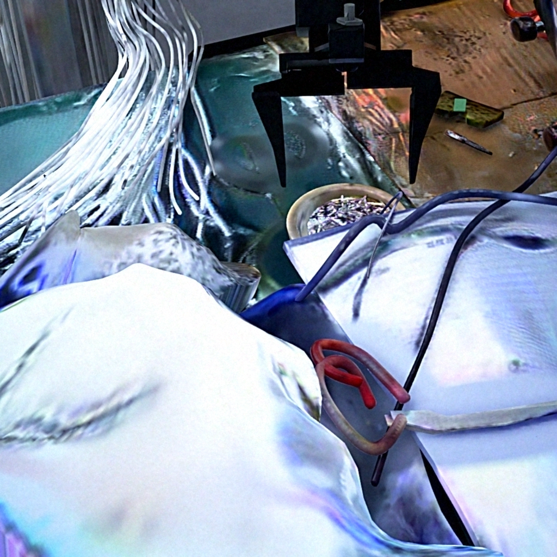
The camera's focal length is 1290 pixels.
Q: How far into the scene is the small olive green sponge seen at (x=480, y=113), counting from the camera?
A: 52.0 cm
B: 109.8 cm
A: B
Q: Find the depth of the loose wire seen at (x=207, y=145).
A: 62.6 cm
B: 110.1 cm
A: B
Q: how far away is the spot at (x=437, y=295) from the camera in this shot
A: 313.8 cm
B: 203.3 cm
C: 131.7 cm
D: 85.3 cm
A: D
